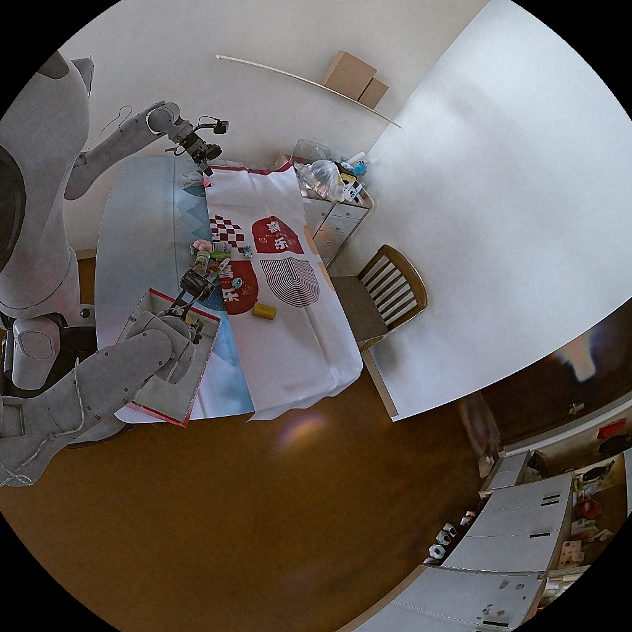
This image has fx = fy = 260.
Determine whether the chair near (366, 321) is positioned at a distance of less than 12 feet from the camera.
Yes
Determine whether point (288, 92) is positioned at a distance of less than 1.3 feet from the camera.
No
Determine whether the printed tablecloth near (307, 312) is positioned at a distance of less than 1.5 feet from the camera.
No
